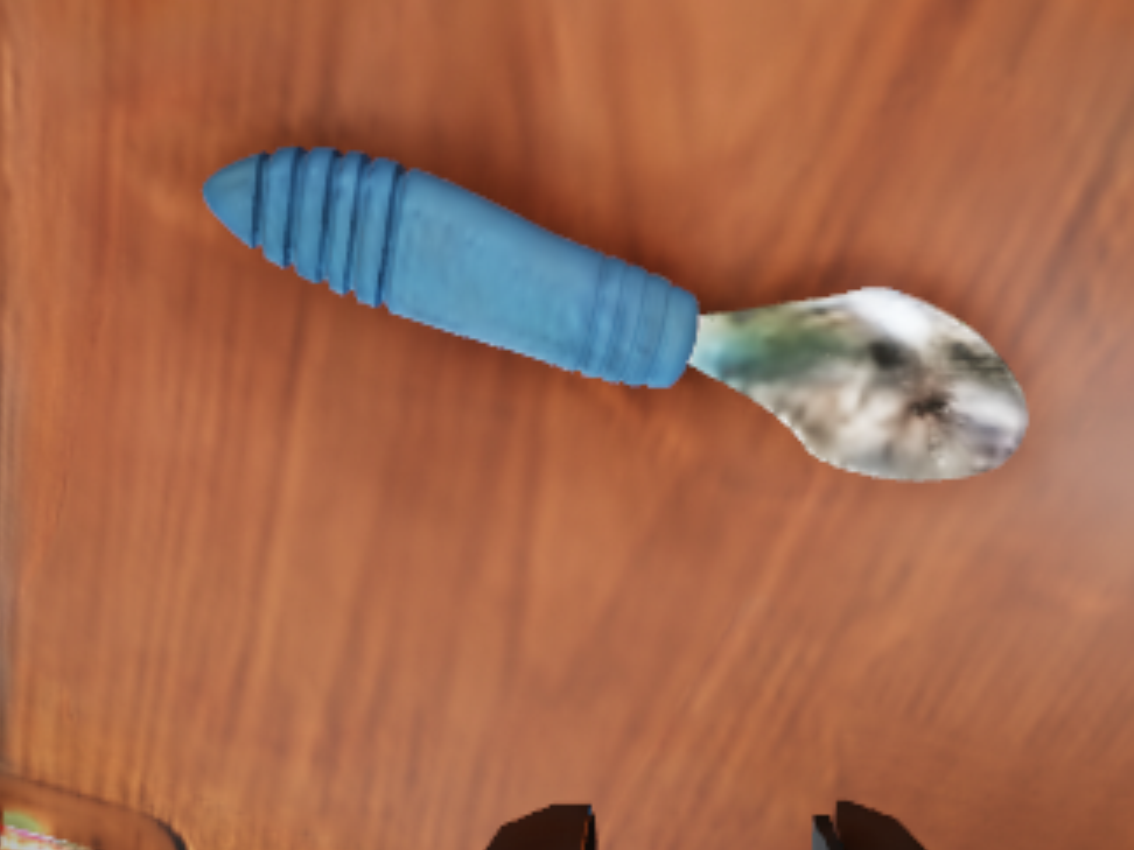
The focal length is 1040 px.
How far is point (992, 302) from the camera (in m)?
0.169
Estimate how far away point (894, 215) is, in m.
0.164
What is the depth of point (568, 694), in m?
0.216
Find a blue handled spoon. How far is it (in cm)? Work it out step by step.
Location: (362, 218)
Endpoints: (203, 189), (1028, 425)
Size in pixels = sqrt((1028 - 203)**2 + (425 - 189)**2) = 858 px
Physical size ~ 13.5 cm
Distance = focal length * physical size / size in pixels = 1040 * 13.5 / 858 = 16.4 cm
